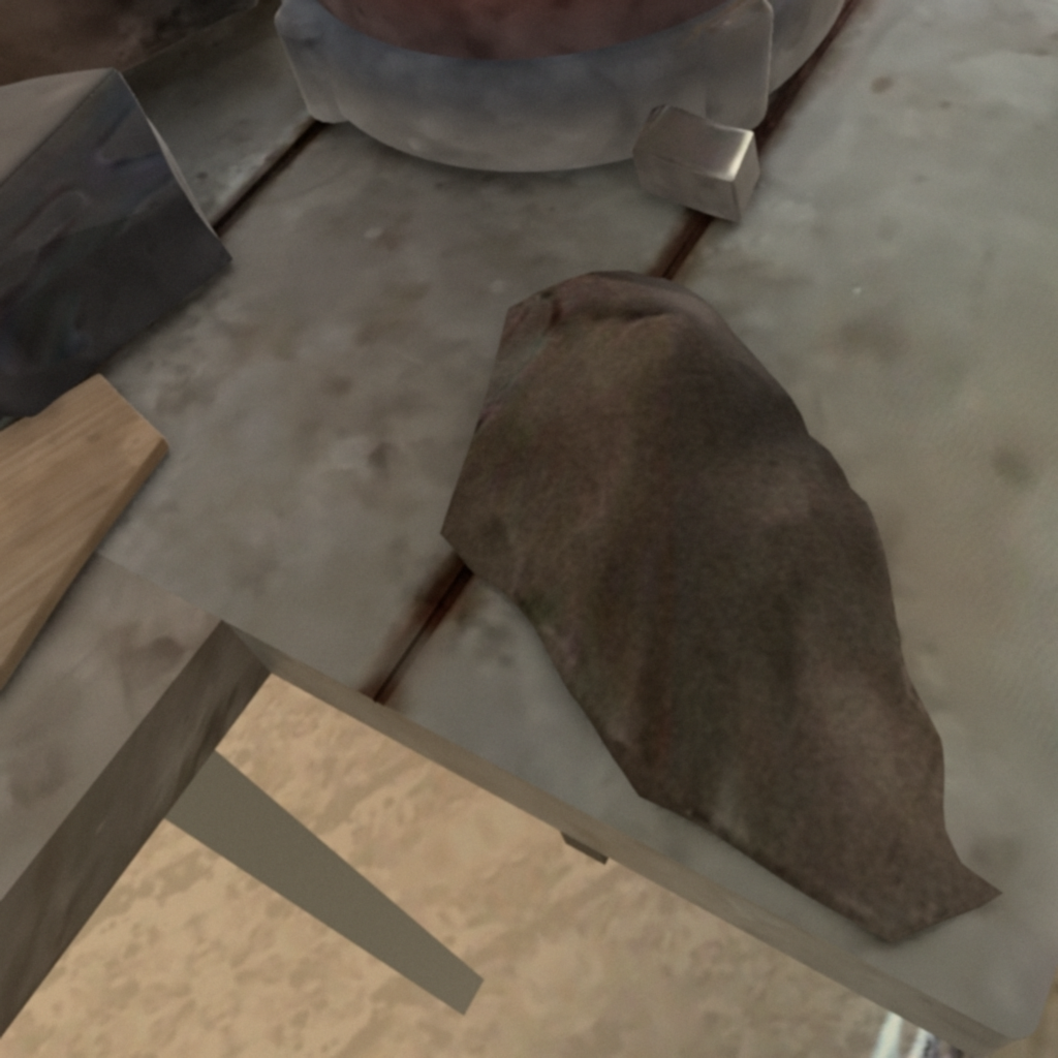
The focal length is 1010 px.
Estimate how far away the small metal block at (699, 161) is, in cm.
37.9
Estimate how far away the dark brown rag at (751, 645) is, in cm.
31.5
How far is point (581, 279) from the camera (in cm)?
37.2
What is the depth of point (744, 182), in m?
0.376
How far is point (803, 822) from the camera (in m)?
0.255
